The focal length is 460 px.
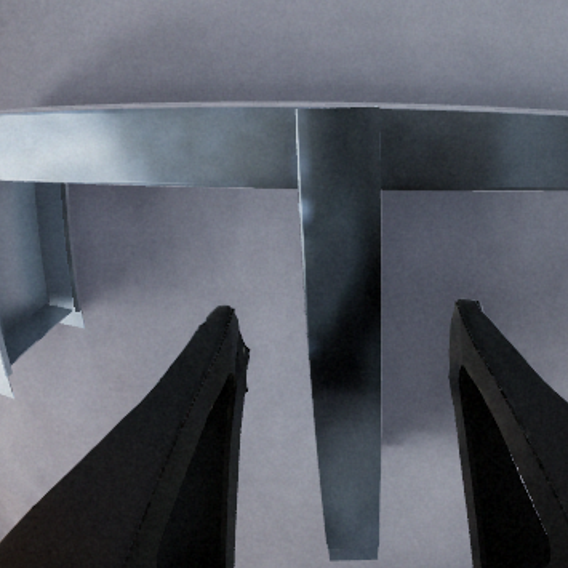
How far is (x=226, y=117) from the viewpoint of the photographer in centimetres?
8.3

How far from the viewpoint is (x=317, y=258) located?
0.091 m

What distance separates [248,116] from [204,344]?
0.146 ft

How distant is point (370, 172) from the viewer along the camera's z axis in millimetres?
83

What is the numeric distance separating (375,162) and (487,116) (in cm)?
2.4

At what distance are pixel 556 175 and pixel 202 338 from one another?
7.8cm

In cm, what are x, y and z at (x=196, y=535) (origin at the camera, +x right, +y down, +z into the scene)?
(-2.0, 5.4, 8.7)

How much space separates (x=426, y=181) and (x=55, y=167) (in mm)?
80

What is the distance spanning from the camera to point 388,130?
0.080 m

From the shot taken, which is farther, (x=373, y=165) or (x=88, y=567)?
(x=373, y=165)

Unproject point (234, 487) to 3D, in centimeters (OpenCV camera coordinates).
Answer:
(-1.2, 4.5, 9.4)

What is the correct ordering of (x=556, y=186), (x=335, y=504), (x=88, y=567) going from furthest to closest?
(x=335, y=504), (x=556, y=186), (x=88, y=567)

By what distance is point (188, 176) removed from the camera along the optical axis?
8.9 cm

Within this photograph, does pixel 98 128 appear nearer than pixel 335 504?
Yes

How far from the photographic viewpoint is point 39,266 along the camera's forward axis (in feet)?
0.514

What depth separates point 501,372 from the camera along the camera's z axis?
2.79 inches

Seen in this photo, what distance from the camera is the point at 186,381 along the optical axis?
7.7cm

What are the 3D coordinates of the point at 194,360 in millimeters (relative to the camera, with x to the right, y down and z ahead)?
(-16, 14, 83)

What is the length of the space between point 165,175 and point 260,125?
0.88 inches

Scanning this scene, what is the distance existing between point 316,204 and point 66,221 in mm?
103

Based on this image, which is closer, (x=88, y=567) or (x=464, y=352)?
(x=88, y=567)

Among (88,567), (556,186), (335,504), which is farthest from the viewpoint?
(335,504)

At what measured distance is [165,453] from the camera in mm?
63
